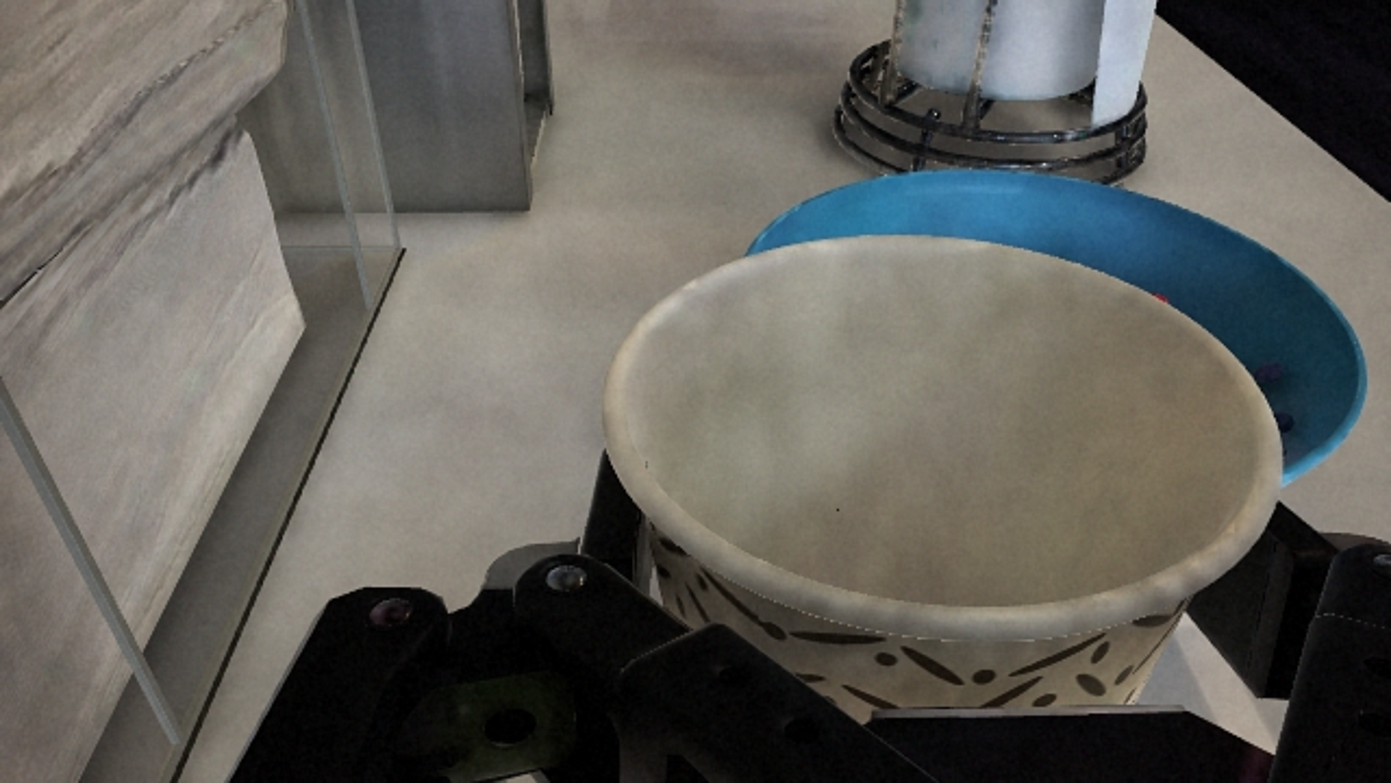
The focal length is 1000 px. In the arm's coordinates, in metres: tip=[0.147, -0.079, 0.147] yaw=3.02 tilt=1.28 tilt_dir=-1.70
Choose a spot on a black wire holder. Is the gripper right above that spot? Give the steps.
Black wire holder: at (1124, 127)
Spot straight below the gripper: (848, 691)
Gap right in the image ≈ 0.186 m
Gap up in the image ≈ 0.348 m
Image right, in the arm's axes = (cos(yaw), sin(yaw)) = (cos(3.02), sin(3.02)) = (-0.993, 0.121)
Image up, in the arm's axes = (-sin(yaw), cos(yaw)) = (-0.121, -0.993)
Move = gap right × image right + gap up × image up = 0.186 × (-0.993, 0.121) + 0.348 × (-0.121, -0.993) = (-0.227, -0.323) m
Goal = tip + move = (0.147, -0.079) + (-0.227, -0.323) = (-0.080, -0.402) m
Length of the move = √((-0.227)² + (-0.323)²) = 0.395 m
Lined up (within 0.02 m)? 0.395 ≥ 0.02, so no
